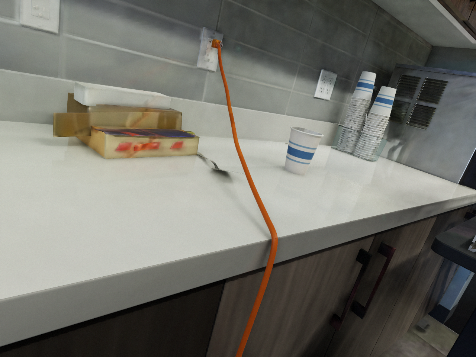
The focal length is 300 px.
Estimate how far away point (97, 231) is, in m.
0.356
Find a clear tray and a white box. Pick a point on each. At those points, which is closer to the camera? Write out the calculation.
Clear tray: pixel (353, 140), depth: about 134.4 cm
White box: pixel (136, 96), depth: about 69.3 cm
Depths: 69.3 < 134.4
Closer to the camera: white box
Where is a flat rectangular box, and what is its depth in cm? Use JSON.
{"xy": [109, 141], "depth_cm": 58.2}
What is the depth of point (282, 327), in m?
0.596
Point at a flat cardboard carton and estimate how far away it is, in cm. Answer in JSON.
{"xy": [84, 115], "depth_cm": 60.2}
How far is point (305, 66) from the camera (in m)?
1.205
